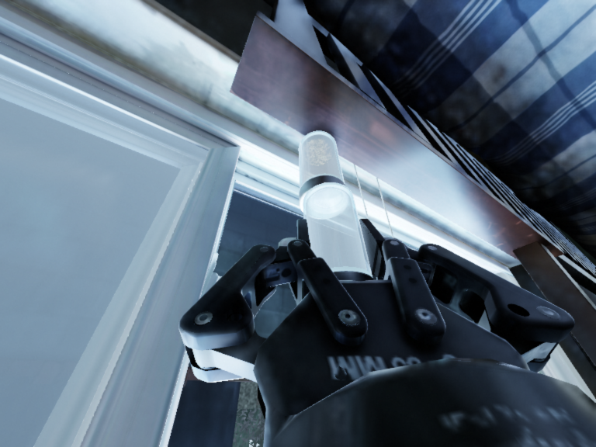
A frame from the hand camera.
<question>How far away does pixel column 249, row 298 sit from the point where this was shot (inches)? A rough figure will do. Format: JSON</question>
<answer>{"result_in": 4}</answer>
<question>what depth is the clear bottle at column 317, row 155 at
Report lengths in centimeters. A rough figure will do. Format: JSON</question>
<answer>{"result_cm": 21}</answer>
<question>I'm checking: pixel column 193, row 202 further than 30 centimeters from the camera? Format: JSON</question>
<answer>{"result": false}</answer>
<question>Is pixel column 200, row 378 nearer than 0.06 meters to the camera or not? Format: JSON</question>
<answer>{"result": false}</answer>
